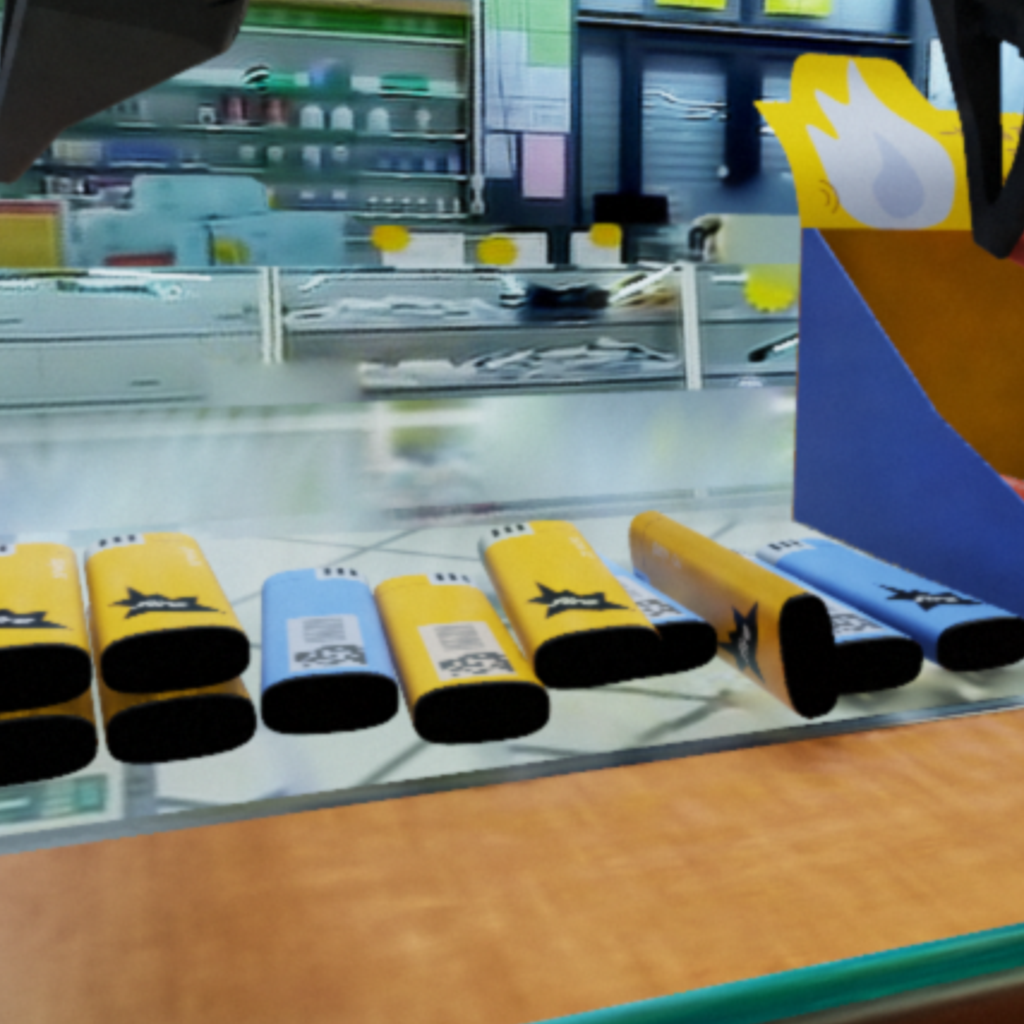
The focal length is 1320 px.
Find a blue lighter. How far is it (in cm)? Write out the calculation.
Position in the image: (351, 682)
Endpoints: (261, 652), (387, 652)
Size in pixels = 387 − 261 = 126 px
Physical size ≈ 2.5 cm
Distance = focal length × physical size ÷ size in pixels = 1320 × 2.5 ÷ 126 = 26.2 cm
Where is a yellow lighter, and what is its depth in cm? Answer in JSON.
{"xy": [775, 610], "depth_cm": 24.7}
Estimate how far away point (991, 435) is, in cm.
43.9
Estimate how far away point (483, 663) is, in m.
0.25
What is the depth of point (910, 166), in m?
0.42
